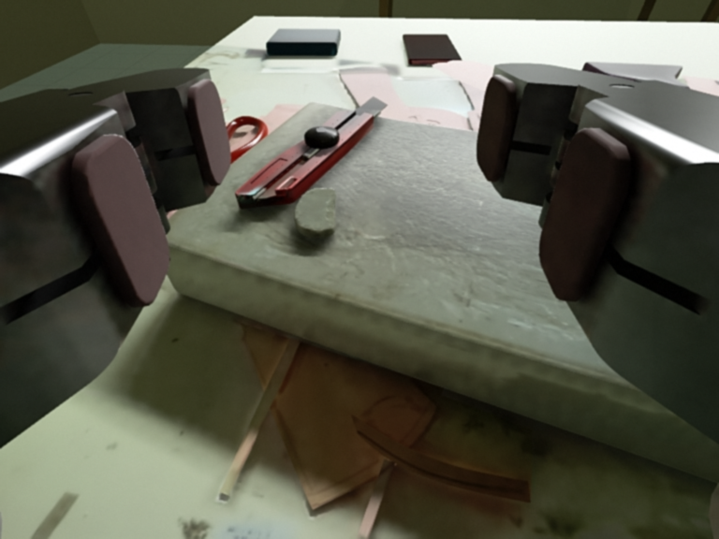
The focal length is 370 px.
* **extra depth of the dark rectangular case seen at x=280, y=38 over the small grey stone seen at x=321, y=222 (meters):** 0.39
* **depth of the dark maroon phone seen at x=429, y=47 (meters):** 0.58
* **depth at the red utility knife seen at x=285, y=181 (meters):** 0.21
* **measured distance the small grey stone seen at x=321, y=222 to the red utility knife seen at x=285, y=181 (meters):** 0.04
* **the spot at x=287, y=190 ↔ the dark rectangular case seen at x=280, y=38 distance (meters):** 0.50
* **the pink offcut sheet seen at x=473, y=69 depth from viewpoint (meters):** 0.37
